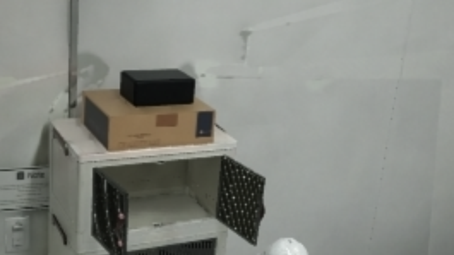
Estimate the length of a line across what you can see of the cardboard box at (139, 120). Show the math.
Real span ≈ 39.0 cm
Endpoints: (80, 120), (215, 120)
Apparent span = 215 - 80 = 135 px
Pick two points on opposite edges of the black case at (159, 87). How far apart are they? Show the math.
Real span ≈ 20.8 cm
Endpoints: (120, 89), (194, 86)
Apparent span = √((194 - 120)² + (89 - 86)²) = 74 px
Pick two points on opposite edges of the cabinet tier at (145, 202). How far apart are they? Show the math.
Real span ≈ 63.2 cm
Endpoints: (49, 192), (263, 216)
Apparent span = √((263 - 49)² + (216 - 192)²) = 215 px
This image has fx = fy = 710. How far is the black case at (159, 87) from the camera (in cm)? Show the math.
Distance from the camera = focal length · real span / apparent span = 710 · 20.8 / 74 = 199.6 cm
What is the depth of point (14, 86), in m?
2.007
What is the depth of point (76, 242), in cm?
190.2
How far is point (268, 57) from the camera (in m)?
2.337
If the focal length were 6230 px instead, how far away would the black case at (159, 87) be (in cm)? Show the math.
Distance from the camera = focal length · real span / apparent span = 6230 · 20.8 / 74 = 1751.1 cm
